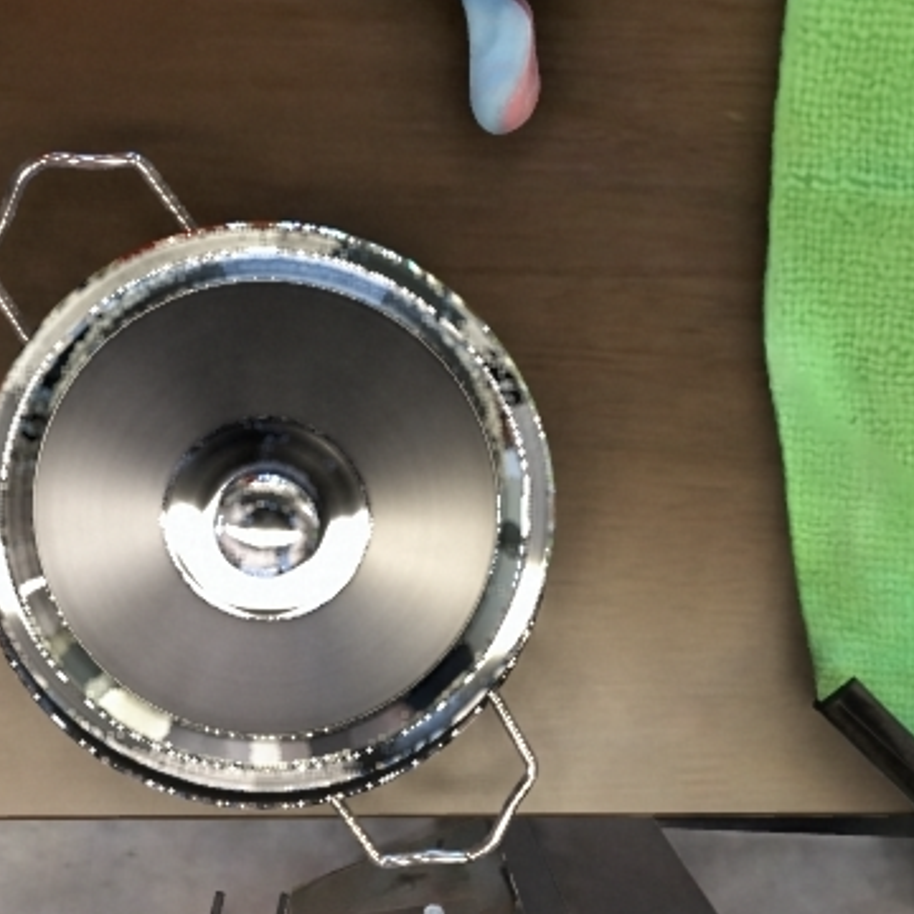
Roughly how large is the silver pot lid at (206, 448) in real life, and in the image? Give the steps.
Actual size: about 9.8 cm
Endpoints: (60, 302), (469, 710)
Apparent size = sqrt((469 - 60)^2 + (710 - 302)^2) = 578 px
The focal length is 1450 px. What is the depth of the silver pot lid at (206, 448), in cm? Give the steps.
Distance from the camera = focal length * actual size / apparent size = 1450 * 9.8 / 578 = 24.6 cm
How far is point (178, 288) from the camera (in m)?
0.240
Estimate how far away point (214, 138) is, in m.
0.268
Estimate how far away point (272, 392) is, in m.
0.243
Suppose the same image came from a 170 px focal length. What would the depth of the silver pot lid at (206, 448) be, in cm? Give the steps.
Distance from the camera = focal length * actual size / apparent size = 170 * 9.8 / 578 = 2.9 cm
